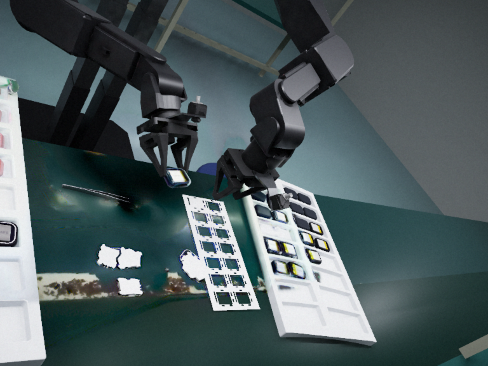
**What's the distance from my viewpoint to the white sheet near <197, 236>?**
approximately 80.9 centimeters

**Compute the depth of the black casing near <179, 179> in camera coordinates.**
approximately 71.0 centimeters

**For this image, determine the depth of the white tray near <298, 301>.**
approximately 83.2 centimeters

**The black casing near <179, 179>: how wide?**
approximately 5.1 centimeters

